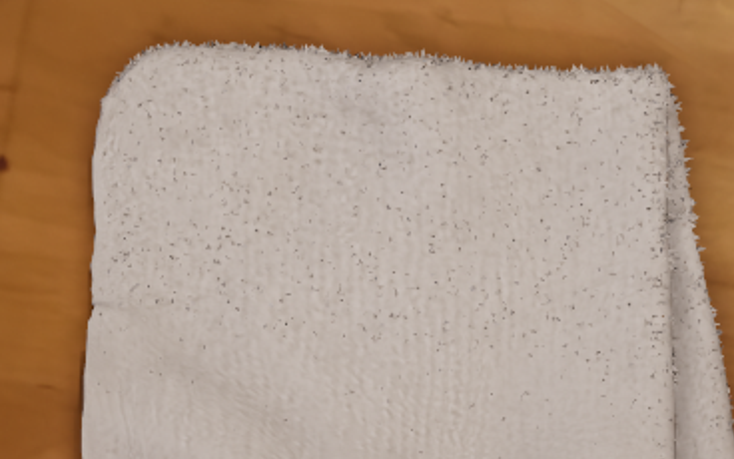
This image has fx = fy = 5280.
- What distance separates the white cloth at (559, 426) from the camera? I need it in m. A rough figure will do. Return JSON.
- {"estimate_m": 1.8}
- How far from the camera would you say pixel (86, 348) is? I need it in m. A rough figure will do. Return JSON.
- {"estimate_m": 1.8}
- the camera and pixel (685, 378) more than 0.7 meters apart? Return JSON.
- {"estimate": true}
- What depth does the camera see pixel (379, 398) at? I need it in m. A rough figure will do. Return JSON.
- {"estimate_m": 1.8}
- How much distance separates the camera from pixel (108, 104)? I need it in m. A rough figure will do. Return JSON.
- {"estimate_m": 1.8}
